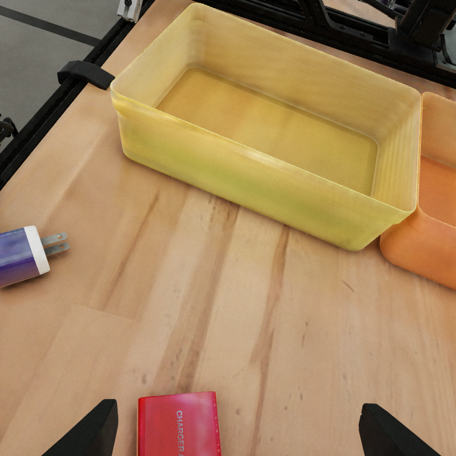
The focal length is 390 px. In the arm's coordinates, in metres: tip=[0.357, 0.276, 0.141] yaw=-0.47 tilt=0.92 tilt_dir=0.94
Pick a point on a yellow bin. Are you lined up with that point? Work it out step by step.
Yellow bin: at (304, 103)
Going straight down, the gripper lands at: (196, 450)
Gap right in the picture ~ 0.108 m
Gap up in the picture ~ 0.346 m
Picture right, in the arm's axes = (cos(yaw), sin(yaw)) = (cos(-0.47), sin(-0.47)) = (0.892, -0.453)
Picture up, in the arm's axes = (-sin(yaw), cos(yaw)) = (0.453, 0.892)
Move = gap right * picture right + gap up * picture up = 0.108 * (0.892, -0.453) + 0.346 * (0.453, 0.892) = (0.253, 0.260) m
New position = tip + move = (0.357, 0.276) + (0.253, 0.260) = (0.610, 0.536) m
Distance to move = sqrt(0.253**2 + 0.260**2) = 0.363 m
Lined up (within 0.02 m)? 0.363 >= 0.02, so no
